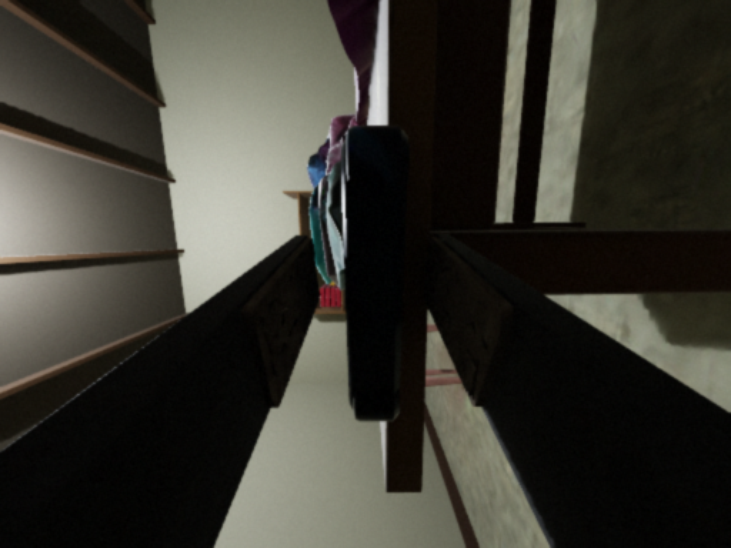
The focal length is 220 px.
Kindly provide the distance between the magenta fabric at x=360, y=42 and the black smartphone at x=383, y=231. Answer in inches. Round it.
8
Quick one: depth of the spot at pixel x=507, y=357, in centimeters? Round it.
4
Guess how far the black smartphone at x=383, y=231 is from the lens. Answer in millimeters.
52
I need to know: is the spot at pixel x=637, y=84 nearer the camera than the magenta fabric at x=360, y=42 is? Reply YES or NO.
NO.
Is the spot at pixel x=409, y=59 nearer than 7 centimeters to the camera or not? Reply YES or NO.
NO.
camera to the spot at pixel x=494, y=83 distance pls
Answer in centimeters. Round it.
16
